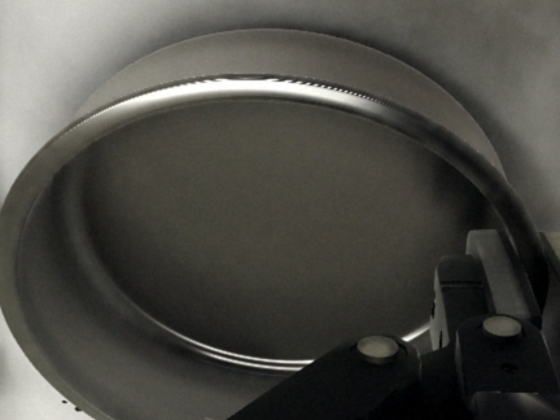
the surface at (450, 239) range from camera: 0.178 m
depth to the surface at (186, 192): 0.176 m
real distance the surface at (521, 237) to the surface at (38, 70): 0.092 m
less depth (the surface at (254, 288) vs the surface at (420, 147)): the surface at (420, 147)
d(the surface at (450, 239), the surface at (254, 288)): 0.043 m
